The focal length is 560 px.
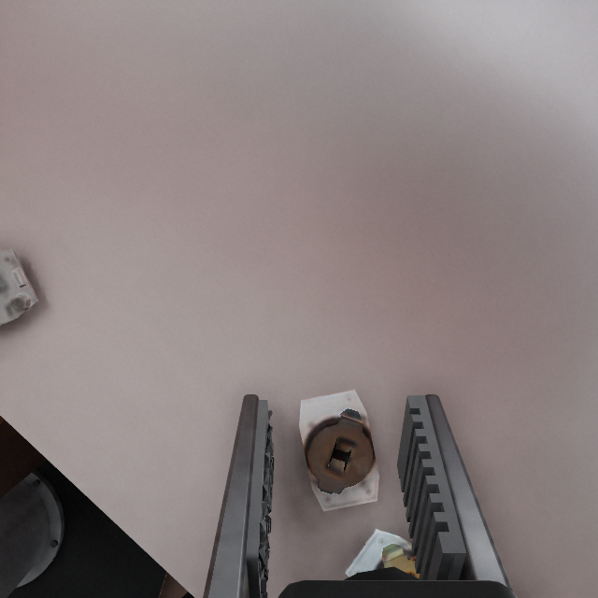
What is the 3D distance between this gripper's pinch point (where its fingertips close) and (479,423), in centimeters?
4.2

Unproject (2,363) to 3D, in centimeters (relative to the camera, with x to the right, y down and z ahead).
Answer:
(-7.8, 1.7, 14.8)

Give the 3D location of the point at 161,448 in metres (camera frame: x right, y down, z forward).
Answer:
(-0.037, 0.040, 0.150)

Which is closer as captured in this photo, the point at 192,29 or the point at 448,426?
the point at 448,426

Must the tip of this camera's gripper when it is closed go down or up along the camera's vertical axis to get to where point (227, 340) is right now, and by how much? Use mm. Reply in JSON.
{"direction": "up", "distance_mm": 21}

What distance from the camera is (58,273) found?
14.6 centimetres

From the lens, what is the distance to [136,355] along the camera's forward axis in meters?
0.148

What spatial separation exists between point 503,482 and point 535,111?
9.8 cm

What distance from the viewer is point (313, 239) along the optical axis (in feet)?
0.478

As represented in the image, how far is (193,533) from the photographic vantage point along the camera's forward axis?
5.99 inches

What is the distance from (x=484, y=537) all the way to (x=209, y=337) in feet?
0.267

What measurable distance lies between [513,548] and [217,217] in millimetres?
120

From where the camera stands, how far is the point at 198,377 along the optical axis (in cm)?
14.9

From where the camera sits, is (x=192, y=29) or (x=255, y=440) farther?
(x=192, y=29)

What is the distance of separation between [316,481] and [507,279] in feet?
0.240

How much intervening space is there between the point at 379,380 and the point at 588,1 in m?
0.110

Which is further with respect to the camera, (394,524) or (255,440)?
(394,524)

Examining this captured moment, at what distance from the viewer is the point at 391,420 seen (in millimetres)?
150

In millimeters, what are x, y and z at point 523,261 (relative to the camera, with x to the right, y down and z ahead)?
(59, -10, 146)

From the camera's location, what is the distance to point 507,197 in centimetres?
14.5

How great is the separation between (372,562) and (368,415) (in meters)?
0.040

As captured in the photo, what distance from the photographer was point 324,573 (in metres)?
0.153

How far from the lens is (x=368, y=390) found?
149 mm

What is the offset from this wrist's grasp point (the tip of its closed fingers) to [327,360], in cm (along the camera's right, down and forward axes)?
(-0.2, -1.5, 1.5)

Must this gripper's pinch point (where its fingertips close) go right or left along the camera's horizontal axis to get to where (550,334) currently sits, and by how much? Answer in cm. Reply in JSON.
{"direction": "right", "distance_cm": 5.7}
